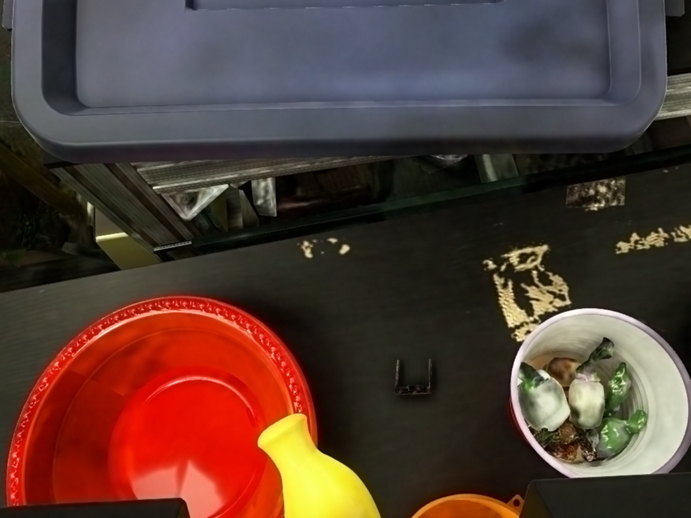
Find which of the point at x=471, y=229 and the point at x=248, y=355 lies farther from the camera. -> The point at x=471, y=229.
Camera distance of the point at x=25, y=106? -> 10.5 inches, roughly.
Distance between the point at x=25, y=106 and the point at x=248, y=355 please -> Straight line: 7.1 inches.
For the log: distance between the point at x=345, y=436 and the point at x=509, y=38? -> Best guess: 10.2 inches.
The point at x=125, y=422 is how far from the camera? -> Maybe 13.5 inches.
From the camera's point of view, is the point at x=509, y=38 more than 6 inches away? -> Yes
